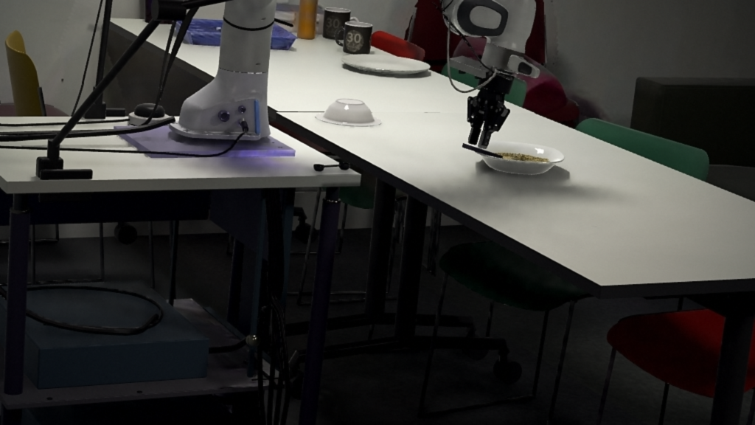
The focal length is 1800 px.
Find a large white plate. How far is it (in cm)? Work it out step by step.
Position in the image: (391, 68)
Edges: (341, 60), (428, 68)
Span in pixels = sqrt((428 - 341)^2 + (68 - 60)^2) = 87 px
Actual span ≈ 25.6 cm
Depth = focal length * actual span / span in pixels = 1800 * 25.6 / 87 = 529.7 cm
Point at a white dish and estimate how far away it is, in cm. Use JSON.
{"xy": [498, 163], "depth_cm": 402.1}
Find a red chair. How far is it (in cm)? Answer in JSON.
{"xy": [657, 348], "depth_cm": 391.2}
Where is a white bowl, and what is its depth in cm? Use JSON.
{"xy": [336, 111], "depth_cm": 443.5}
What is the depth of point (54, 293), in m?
4.020
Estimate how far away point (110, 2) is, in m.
4.116
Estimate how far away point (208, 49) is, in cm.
535.1
